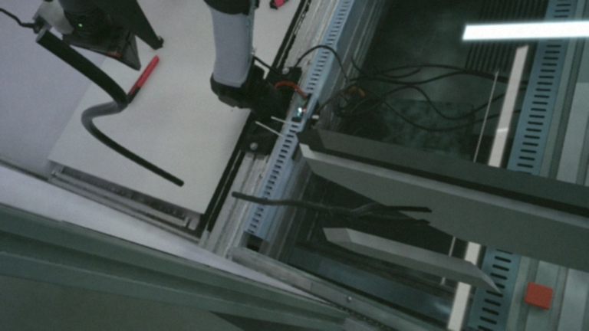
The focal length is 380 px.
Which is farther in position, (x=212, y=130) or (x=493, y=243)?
(x=212, y=130)

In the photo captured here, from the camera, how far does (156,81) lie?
1.04 meters

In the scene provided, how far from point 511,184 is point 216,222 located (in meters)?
0.64

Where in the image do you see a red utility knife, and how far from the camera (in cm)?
(146,71), 105.9 cm

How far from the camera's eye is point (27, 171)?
3.660 ft

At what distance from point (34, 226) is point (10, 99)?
1.12m

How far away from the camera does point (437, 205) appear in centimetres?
17.6

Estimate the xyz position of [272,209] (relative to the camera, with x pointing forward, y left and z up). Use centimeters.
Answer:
(69.1, 3.9, -8.0)

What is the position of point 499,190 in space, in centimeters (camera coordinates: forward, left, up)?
(14.8, -7.9, -1.0)

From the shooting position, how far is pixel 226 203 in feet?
2.42

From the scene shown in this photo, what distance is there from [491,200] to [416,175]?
0.03 m

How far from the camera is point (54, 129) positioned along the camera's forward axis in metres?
1.17

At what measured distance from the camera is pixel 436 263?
0.22 metres

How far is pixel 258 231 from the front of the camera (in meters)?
0.67

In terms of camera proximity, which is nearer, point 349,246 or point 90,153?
point 349,246

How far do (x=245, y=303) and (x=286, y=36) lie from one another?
2.154ft

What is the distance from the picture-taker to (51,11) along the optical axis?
0.63m

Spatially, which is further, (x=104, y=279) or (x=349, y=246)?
(x=349, y=246)
